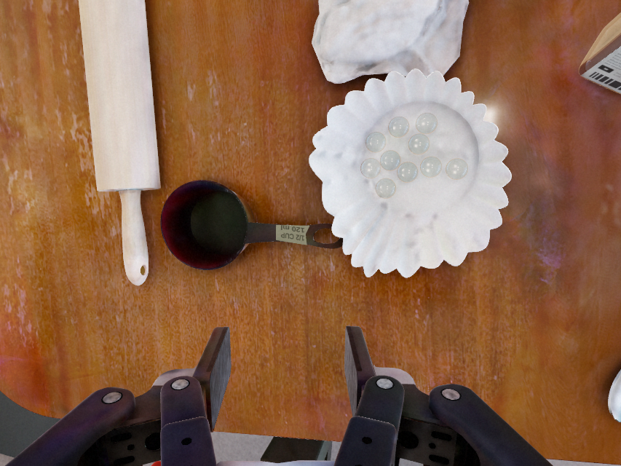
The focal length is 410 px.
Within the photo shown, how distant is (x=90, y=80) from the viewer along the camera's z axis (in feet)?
1.205

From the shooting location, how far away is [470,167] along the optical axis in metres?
0.350

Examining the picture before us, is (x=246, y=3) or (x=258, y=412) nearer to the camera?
(x=246, y=3)

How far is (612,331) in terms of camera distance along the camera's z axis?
338 mm

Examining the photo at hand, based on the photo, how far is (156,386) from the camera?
133 millimetres

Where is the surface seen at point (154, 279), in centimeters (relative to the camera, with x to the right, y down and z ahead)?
(-16.5, 5.0, 43.5)

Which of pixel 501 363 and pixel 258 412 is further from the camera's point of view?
pixel 258 412

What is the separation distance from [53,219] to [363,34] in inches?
15.08

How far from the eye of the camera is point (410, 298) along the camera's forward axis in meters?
0.373

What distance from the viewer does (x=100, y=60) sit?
0.361 metres

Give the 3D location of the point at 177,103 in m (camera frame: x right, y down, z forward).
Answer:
(-0.133, -0.130, 0.410)

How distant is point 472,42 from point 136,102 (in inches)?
11.66

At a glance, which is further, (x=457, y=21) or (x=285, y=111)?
(x=285, y=111)

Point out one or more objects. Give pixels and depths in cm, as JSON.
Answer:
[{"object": "black measuring cup", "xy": [211, 240], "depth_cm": 41.2}, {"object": "rolling pin", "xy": [113, 137], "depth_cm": 36.6}]

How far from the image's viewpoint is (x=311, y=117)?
0.379m

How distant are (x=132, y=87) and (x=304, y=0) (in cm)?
17.4

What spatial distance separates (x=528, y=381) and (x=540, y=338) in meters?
0.039

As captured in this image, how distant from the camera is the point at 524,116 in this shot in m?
0.339
